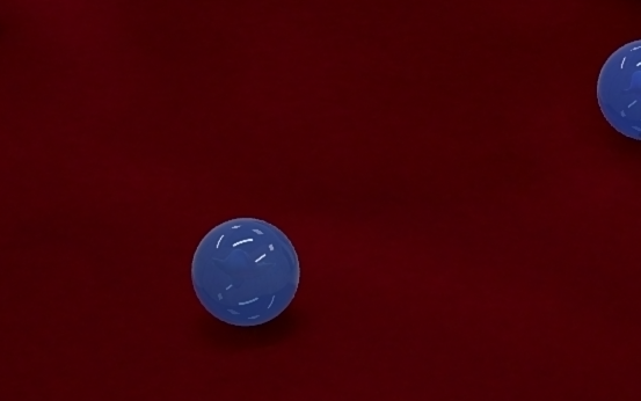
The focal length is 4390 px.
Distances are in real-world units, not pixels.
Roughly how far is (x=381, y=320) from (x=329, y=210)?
0.032 meters

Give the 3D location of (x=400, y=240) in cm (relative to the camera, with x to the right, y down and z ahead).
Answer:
(1.0, 0.5, 57.2)

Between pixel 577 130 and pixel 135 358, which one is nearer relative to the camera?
pixel 135 358

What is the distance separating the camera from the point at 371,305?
1.828ft

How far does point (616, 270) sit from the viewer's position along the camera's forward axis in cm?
56.1

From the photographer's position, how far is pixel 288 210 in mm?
583

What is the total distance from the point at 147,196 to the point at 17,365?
48 millimetres

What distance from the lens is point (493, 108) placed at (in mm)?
608

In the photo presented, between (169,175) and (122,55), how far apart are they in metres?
0.041

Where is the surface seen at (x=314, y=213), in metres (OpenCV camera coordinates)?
(-0.001, 0.002, 0.581)

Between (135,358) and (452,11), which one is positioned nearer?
(135,358)

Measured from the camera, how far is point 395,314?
0.554m

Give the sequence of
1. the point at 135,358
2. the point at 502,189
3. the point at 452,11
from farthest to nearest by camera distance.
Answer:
the point at 452,11 > the point at 502,189 > the point at 135,358

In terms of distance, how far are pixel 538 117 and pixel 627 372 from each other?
0.076m

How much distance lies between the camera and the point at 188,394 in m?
0.539

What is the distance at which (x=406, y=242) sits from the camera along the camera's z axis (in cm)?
57.1

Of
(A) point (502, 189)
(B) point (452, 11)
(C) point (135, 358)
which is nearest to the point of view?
(C) point (135, 358)

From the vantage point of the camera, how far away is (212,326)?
55.5 centimetres

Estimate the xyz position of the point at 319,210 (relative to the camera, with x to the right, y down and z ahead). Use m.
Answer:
(0.000, 0.001, 0.582)

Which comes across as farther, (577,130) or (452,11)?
(452,11)

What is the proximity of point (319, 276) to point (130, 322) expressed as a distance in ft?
0.085

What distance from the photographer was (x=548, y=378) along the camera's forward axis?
53.6 cm

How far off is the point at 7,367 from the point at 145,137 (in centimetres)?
6.7
